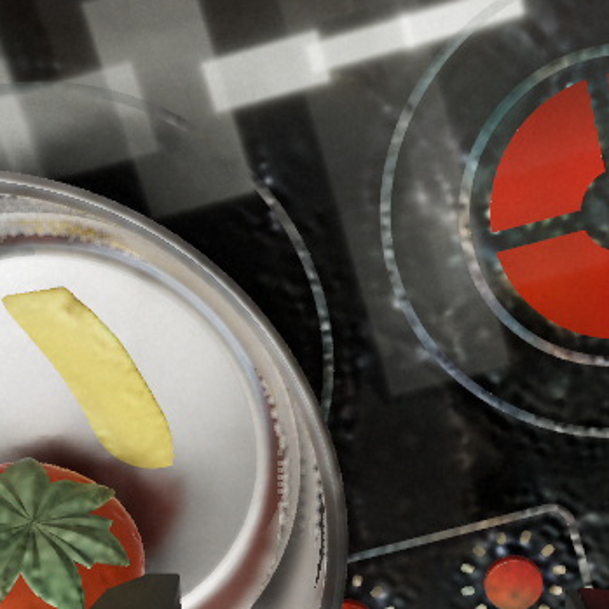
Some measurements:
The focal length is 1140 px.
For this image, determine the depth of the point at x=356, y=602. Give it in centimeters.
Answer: approx. 23.5 centimeters
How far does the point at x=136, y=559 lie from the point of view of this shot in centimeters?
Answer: approx. 20.6 centimeters
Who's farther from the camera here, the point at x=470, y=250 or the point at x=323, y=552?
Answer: the point at x=470, y=250
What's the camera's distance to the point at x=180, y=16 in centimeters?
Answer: approx. 21.3 centimeters
